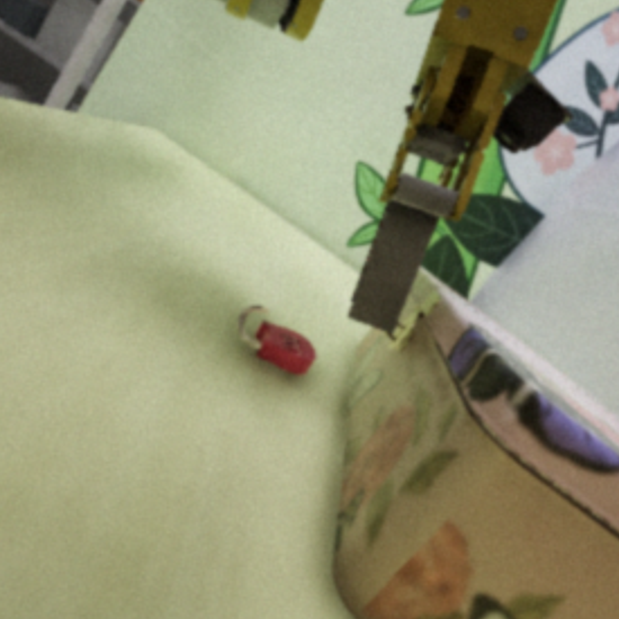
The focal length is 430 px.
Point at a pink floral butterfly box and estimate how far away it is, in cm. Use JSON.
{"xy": [593, 554], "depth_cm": 11.0}
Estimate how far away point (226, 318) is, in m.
0.235
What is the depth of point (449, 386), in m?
0.142
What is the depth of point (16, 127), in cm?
27.7
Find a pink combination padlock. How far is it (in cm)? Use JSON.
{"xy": [271, 347], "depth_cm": 21.8}
